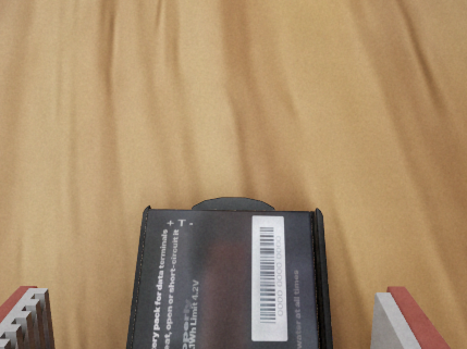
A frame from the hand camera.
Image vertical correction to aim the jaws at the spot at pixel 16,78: up
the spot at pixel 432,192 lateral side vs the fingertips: right
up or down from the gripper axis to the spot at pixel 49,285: down
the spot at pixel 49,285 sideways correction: left 5.6 centimetres
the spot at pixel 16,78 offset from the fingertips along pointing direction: 9.9 centimetres
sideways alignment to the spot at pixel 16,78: left 8.6 centimetres
